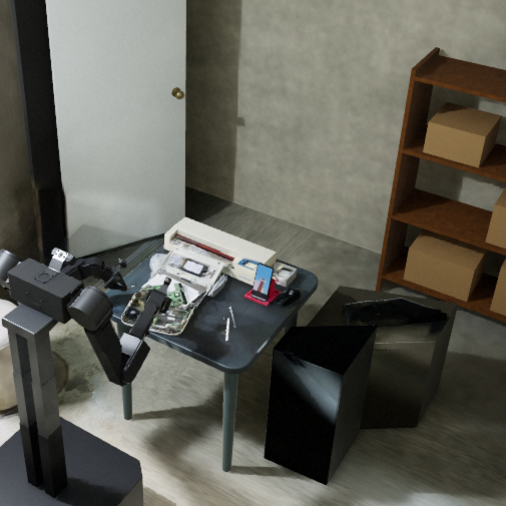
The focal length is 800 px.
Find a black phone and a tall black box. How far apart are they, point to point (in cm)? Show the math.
Black phone: at (262, 283), depth ≈ 352.4 cm
Tall black box: at (313, 432), depth ≈ 347.8 cm
Difference in the image plane ≈ 68.2 cm
Depth difference = 352.4 - 347.8 = 4.6 cm
Straight-line distance = √(difference in the image plane² + depth difference²) = √(68.2² + 4.6²) = 68.4 cm
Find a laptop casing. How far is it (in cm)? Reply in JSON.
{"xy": [191, 281], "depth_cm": 360.8}
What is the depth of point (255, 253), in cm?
370.0
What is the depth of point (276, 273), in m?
3.650
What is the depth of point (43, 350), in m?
2.842
